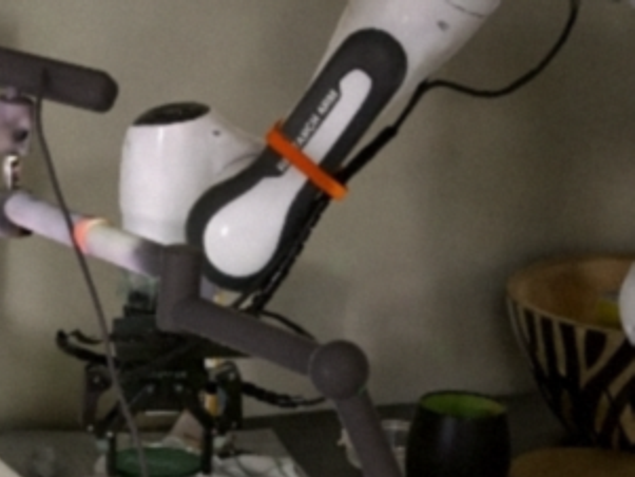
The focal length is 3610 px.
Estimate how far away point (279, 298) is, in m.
3.78
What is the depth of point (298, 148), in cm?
306.0
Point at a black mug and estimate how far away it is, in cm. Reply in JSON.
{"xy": [477, 463], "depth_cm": 348.4}
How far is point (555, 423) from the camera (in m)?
3.83
